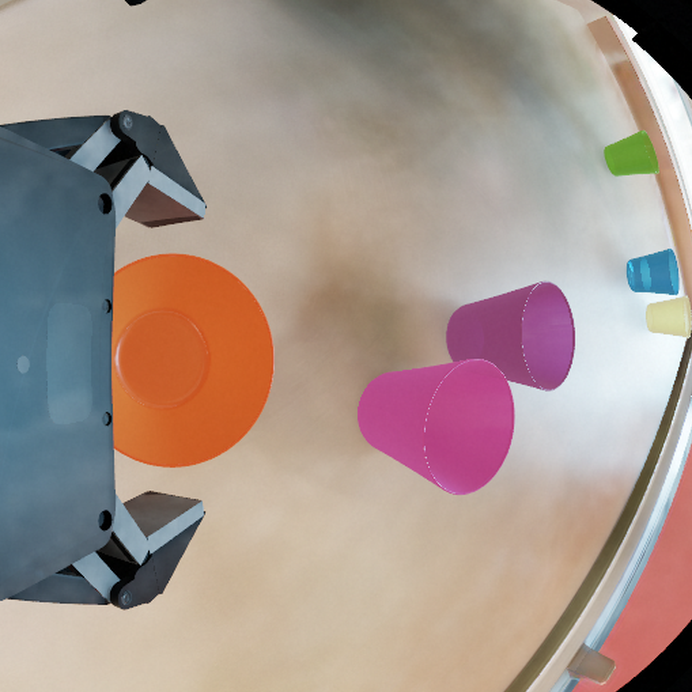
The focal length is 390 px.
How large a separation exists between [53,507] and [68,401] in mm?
21

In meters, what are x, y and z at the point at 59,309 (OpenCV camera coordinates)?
(-0.054, -0.008, 0.061)

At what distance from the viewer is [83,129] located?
3.06 inches

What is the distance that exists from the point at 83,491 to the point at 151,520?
0.06 m

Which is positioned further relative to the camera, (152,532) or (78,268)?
(152,532)

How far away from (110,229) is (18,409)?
0.04 m

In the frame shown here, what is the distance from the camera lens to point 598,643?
1.754 ft

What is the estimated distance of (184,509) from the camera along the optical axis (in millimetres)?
125

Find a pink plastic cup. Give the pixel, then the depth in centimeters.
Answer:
(399, 420), 21.5 centimeters

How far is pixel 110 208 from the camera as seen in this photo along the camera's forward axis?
7.3 centimetres

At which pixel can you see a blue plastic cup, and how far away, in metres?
(658,268), 0.476 metres

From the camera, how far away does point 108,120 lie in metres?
0.09

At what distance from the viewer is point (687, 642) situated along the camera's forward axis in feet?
0.03

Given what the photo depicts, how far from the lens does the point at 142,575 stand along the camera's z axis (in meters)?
0.09

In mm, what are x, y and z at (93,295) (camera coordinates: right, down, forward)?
(-52, -11, 70)

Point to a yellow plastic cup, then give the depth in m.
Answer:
(669,310), 0.539 m

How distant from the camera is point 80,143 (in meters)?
0.08

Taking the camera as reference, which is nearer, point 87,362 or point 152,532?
point 87,362

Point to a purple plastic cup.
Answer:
[541,333]

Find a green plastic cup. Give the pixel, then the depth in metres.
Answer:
(626,161), 0.490 metres

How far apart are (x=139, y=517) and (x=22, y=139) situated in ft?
0.38
